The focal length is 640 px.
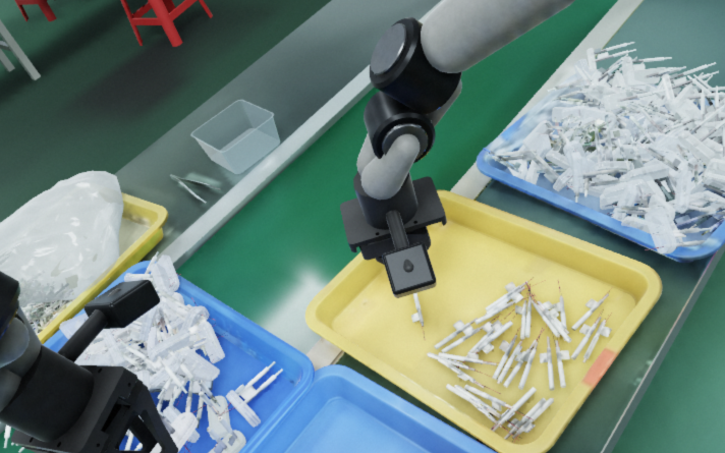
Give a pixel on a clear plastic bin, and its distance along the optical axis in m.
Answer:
[245,124], 1.160 m

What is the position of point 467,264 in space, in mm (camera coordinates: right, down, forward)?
(129, 46, 780)

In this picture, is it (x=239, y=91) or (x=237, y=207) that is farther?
(x=239, y=91)

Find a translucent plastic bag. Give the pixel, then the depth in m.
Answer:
(59, 231), 0.918 m

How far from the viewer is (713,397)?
1313 mm

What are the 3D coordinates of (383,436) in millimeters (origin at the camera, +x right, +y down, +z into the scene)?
(21, 214, 646)

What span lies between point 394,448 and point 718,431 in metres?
0.95

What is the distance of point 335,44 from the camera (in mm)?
1308

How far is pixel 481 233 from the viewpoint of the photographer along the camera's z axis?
811mm

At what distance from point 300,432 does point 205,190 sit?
51.8 cm

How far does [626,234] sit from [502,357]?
196mm

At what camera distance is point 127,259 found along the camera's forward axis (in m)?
0.93

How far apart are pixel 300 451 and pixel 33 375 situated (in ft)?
1.01

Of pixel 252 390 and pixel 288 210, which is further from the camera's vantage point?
pixel 288 210

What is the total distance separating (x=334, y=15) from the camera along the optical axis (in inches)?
55.30

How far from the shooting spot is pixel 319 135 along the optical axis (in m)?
1.10

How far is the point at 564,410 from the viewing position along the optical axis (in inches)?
22.77

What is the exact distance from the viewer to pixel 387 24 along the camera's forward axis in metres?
1.30

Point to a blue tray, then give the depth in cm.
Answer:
(372,427), 65.7 cm

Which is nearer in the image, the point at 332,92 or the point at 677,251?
the point at 677,251
